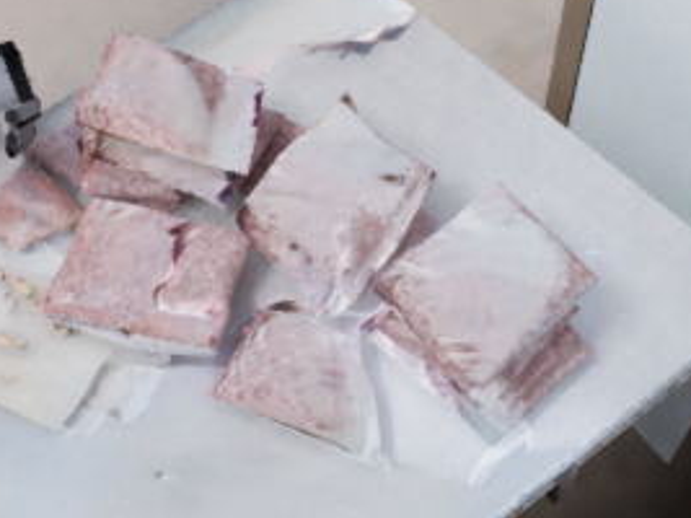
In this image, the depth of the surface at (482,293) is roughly 1.5m.
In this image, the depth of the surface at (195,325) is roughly 1.6m.
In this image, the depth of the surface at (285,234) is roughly 1.6m.
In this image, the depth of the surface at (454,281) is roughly 1.5m.
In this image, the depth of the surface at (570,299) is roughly 1.5m.
